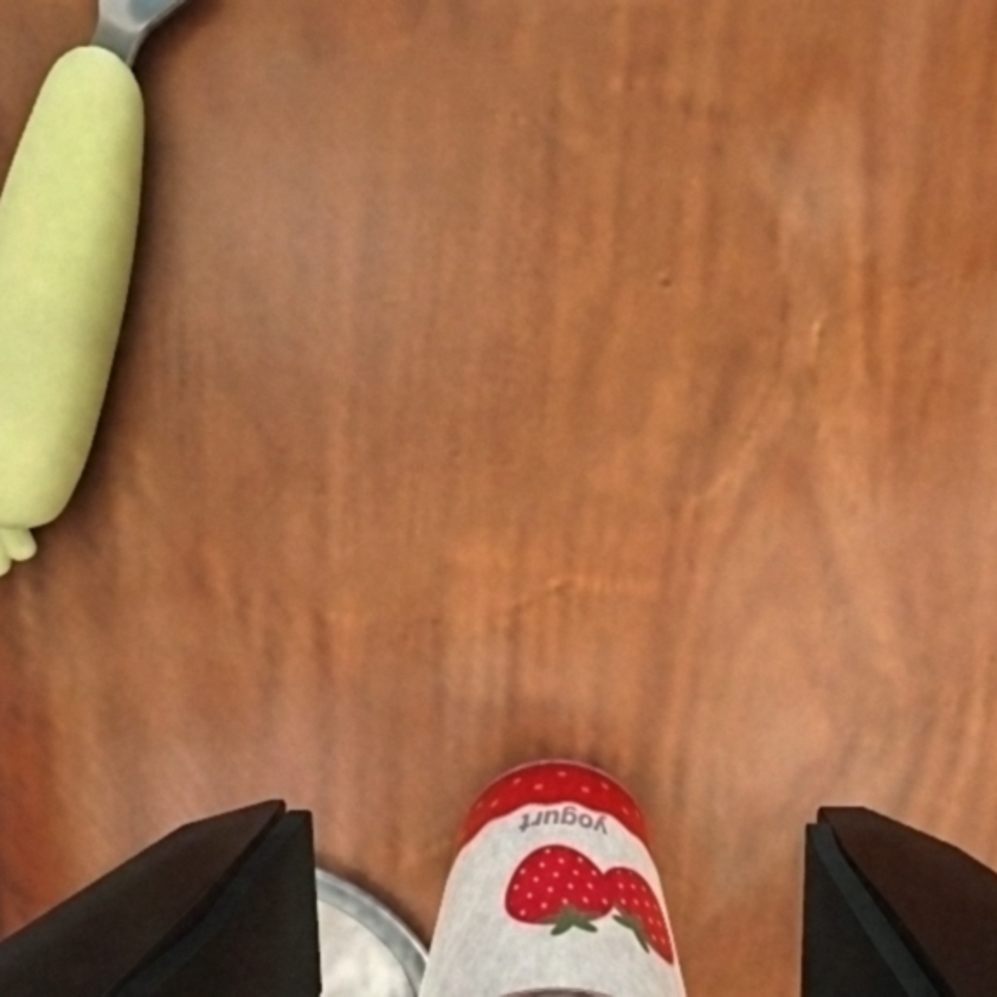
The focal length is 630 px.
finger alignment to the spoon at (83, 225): left 8.5 cm; up 8.5 cm
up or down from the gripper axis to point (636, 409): up
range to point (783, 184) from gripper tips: 13.0 cm
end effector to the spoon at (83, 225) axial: 5.4 cm
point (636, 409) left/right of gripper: right
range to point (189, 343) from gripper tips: 12.2 cm
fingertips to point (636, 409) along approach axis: 7.2 cm
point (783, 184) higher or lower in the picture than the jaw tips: higher
